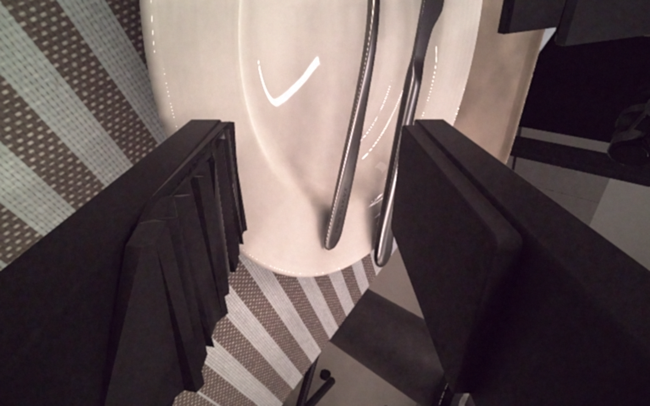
Question: The silver fork within 10 cm of the fingers' ends? (Y/N)
Answer: Y

Question: Up-down offset from the TCP line to pixel (114,125), per the wrist camera? Answer in centimeters.
Answer: 0.3 cm up

Question: remaining TCP advance to pixel (371,217)? Answer in centimeters.
Answer: 9.4 cm

Question: How much should the claw move across and up or down to aim at pixel (371,217)? Answer in centimeters.
Answer: 3.1 cm to the right, then 6.6 cm down

Question: Say whether the arm needs to shift left or right to align with pixel (114,125).
Answer: left

Question: Which way, up or down in the wrist camera picture, should the jaws move so they point straight at pixel (580,35)?
Answer: up

Question: How should I move, left or right, to get my gripper in line with pixel (580,35)?
Answer: right

Question: I want to know how far pixel (114,125) is from the camera. Answer in centimeters.
Answer: 11.3 cm

